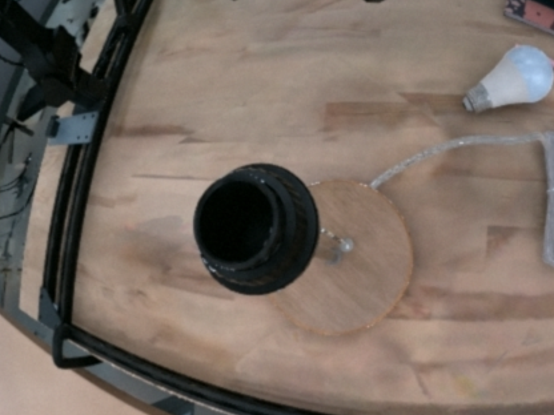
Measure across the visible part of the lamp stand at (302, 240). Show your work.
Real size ~ 12.4 cm
Endpoints: (286, 316), (315, 183)
Size in the image = sqrt((315 - 286)**2 + (316 - 183)**2) = 136 px
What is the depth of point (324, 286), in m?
0.283
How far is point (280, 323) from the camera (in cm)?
31.9
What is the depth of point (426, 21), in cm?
35.7
